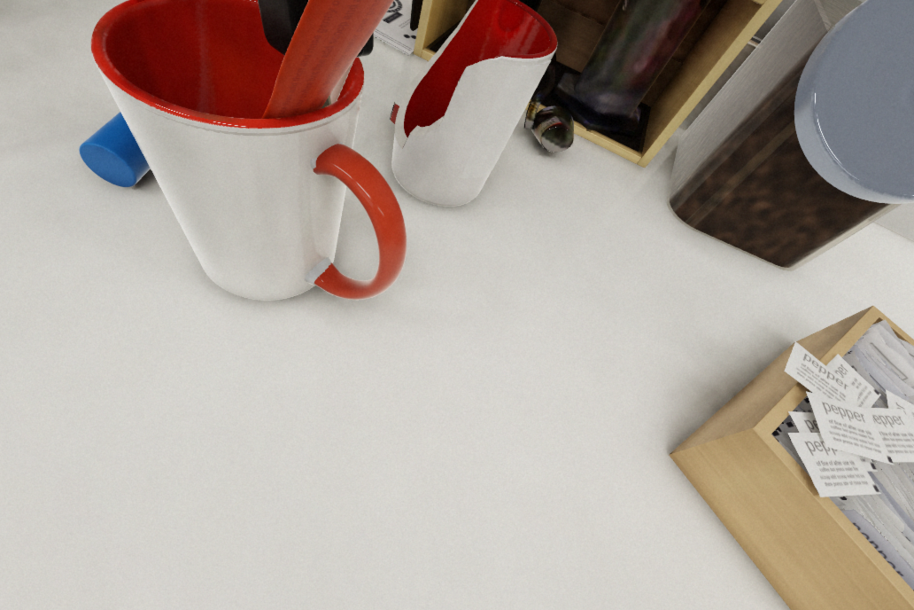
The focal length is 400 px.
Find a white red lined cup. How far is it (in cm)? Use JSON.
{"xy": [466, 125], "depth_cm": 23.4}
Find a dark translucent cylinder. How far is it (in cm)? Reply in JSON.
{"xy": [616, 80], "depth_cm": 37.6}
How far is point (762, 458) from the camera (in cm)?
18.5
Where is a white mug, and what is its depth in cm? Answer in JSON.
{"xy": [213, 180], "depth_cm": 14.2}
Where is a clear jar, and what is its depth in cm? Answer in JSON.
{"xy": [768, 173], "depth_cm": 30.5}
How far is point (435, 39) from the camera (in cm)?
42.0
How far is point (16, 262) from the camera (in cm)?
19.8
